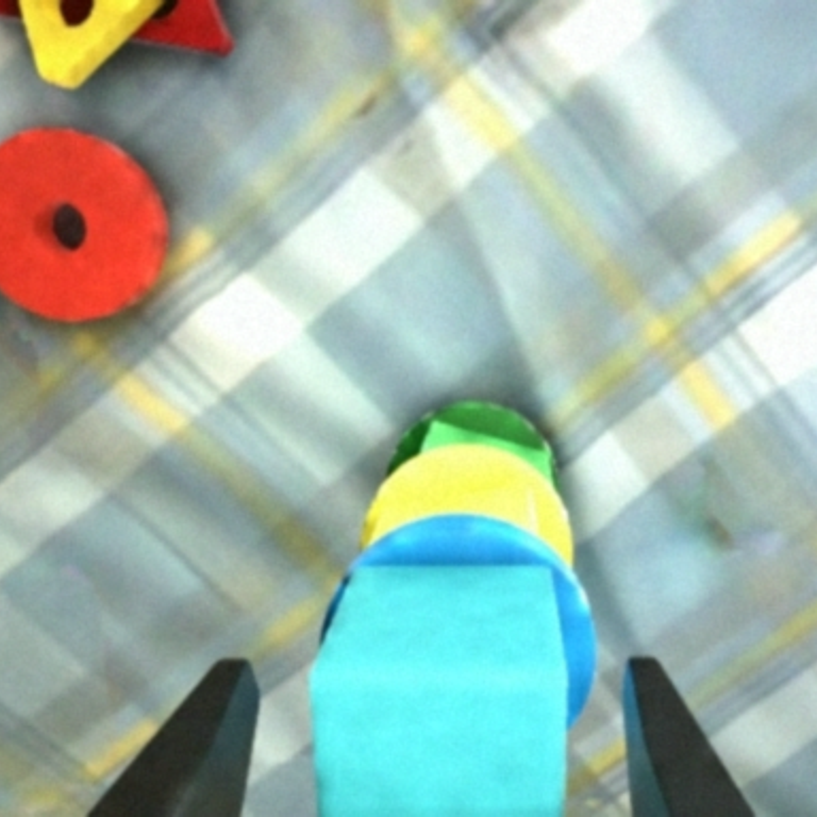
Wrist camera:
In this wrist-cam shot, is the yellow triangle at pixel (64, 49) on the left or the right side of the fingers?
left
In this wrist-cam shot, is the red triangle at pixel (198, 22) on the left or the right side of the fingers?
left
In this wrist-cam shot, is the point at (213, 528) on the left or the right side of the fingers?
left
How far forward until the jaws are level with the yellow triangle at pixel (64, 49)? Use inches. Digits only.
4.4
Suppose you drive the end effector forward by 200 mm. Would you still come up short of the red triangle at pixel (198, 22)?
No.
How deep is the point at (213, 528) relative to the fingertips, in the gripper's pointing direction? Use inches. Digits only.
3.1
